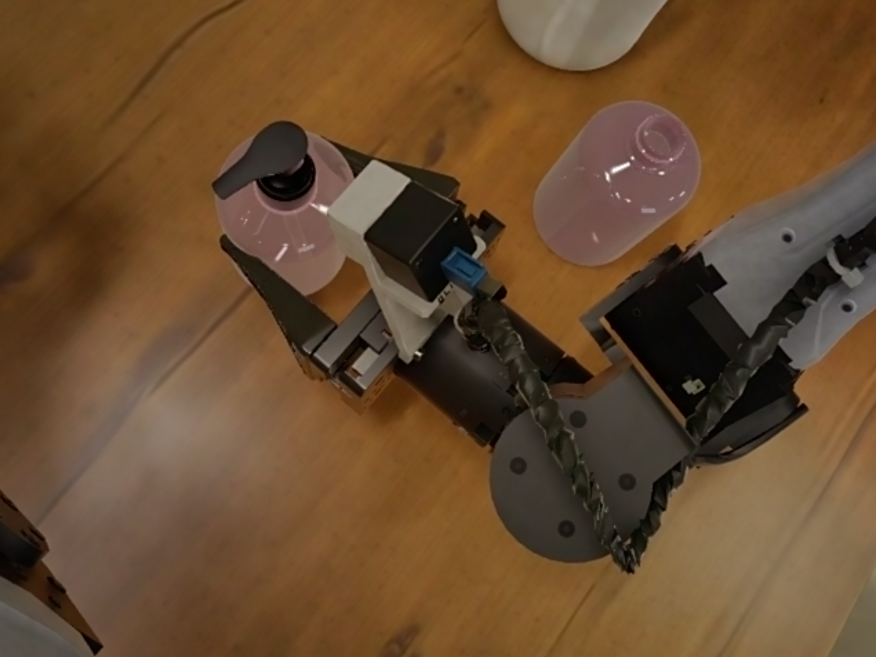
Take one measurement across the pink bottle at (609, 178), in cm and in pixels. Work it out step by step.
Real size ≈ 6.1 cm
Edges: (572, 141), (657, 226)
Apparent size = √((657 - 572)² + (226 - 141)²) = 120 px
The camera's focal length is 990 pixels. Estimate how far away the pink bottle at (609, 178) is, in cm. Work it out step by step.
Distance from the camera = focal length × real size / apparent size = 990 × 6.1 / 120 = 50.3 cm
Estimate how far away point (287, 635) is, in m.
0.491
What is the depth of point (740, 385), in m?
0.354
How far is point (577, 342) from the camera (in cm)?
56.3
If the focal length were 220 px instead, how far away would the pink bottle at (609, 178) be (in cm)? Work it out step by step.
Distance from the camera = focal length × real size / apparent size = 220 × 6.1 / 120 = 11.2 cm
